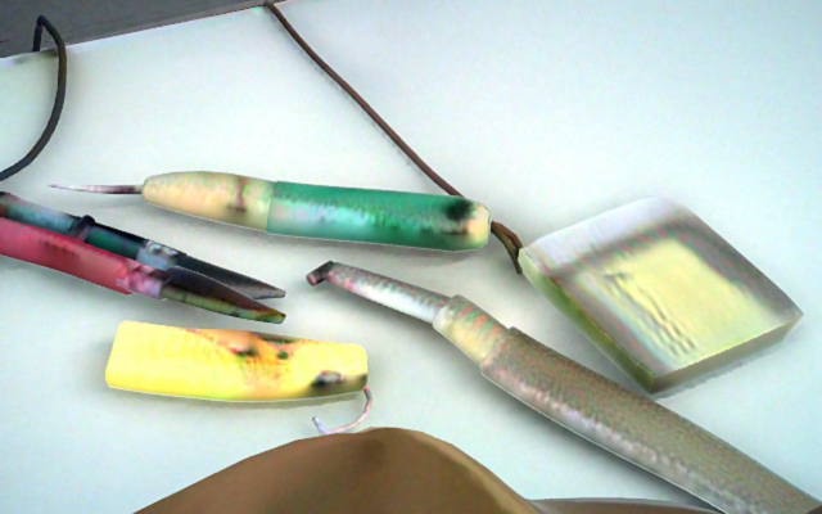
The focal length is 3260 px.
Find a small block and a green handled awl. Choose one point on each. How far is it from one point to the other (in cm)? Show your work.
Small block: pixel (610, 282), depth ≈ 97.3 cm
Green handled awl: pixel (316, 211), depth ≈ 98.1 cm
Gap across the image ≈ 9.0 cm
Depth gap = 98.1 − 97.3 = 0.8 cm
Distance = √(gap across the image² + depth gap²) = √(9.0² + 0.8²) = 9.0 cm
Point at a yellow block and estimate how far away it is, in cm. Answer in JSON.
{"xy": [156, 350], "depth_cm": 93.8}
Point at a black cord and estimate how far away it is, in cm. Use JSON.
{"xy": [36, 41], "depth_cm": 105.8}
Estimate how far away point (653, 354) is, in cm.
95.0
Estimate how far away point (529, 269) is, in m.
0.98
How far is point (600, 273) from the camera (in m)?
0.98
